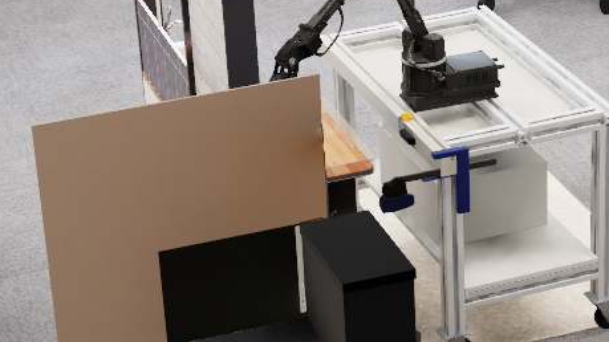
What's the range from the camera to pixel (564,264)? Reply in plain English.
About 4.19 metres from the camera.
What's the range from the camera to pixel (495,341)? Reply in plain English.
About 4.29 metres from the camera.
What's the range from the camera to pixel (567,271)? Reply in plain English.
About 4.20 metres from the camera.
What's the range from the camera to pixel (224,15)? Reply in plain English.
About 3.72 metres from the camera.
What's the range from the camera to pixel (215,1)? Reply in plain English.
About 3.81 metres from the camera.
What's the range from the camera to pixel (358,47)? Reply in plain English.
About 4.52 metres from the camera.
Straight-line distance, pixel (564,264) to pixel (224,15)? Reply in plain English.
Around 0.98 metres, point to point.
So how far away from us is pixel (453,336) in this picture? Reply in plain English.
Approximately 4.16 metres.
